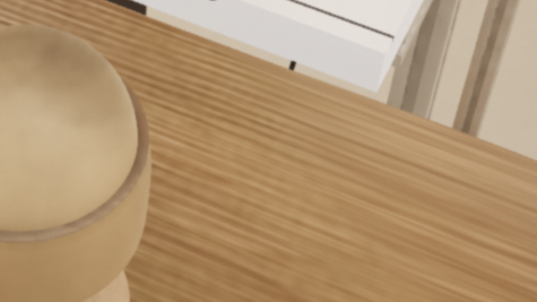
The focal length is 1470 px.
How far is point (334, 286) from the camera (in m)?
0.410
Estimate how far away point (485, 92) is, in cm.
110.8
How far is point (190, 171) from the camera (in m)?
0.435
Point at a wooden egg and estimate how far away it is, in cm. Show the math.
Pixel: (18, 100)
Opposite edges: (24, 25), (24, 230)
Apparent span = 230 - 25 = 205 px
Actual span ~ 3.7 cm
Depth = focal length * actual span / apparent span = 1470 * 3.7 / 205 = 26.5 cm
